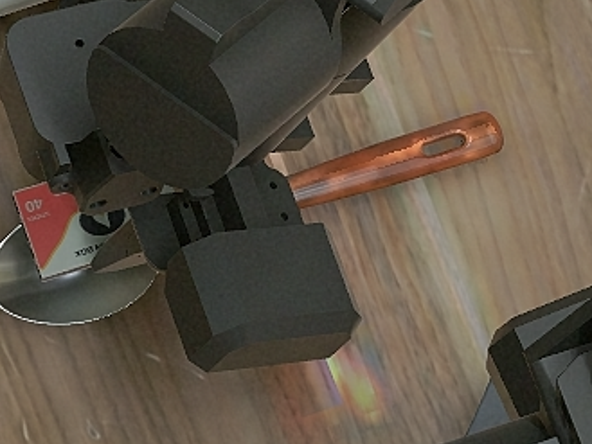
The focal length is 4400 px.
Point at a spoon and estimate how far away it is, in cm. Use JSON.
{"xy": [488, 141], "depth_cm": 162.2}
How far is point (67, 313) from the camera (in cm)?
159.5
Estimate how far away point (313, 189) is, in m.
1.61
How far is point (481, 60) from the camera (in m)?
1.64
